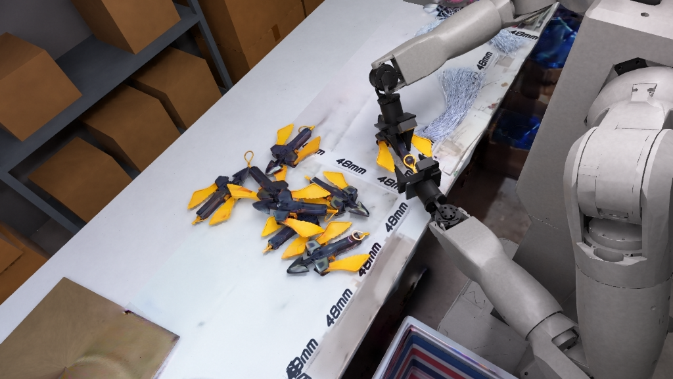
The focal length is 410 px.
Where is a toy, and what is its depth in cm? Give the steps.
Position in the image: (307, 230)
Endpoints: (283, 224), (310, 183)
Size in the image = √((310 - 283)² + (224 - 183)²) = 49 px
True size ≈ 14.6 cm
Distance from the camera = focal length · true size / size in the image = 410 · 14.6 / 49 = 122.2 cm
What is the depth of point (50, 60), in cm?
159.9
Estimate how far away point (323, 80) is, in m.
1.532
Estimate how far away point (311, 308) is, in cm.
103.1
